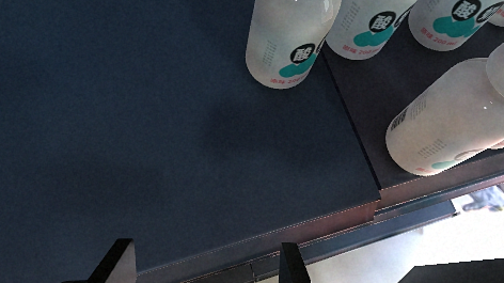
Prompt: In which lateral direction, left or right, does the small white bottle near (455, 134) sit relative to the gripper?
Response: Pretty sure it's right.

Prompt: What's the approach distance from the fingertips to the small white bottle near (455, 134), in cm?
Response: Looks like 8.6 cm.

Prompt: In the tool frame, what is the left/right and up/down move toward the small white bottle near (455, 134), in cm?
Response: You'd move 15.6 cm to the right and 4.2 cm up.

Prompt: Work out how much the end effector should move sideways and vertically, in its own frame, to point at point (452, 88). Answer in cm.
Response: Aligning the claw with point (452, 88) in gripper coordinates takes 15.0 cm to the right and 7.1 cm up.

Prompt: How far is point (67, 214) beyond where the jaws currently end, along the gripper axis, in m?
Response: 0.104 m in the pointing direction.

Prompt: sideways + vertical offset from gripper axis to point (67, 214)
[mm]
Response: The sideways and vertical offset from the gripper's axis to point (67, 214) is 116 mm to the left and 23 mm down.

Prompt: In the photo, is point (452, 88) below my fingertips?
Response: No.

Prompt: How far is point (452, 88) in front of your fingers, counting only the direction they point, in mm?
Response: 88 mm in the pointing direction.

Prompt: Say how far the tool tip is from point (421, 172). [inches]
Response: That's about 8.3 in.

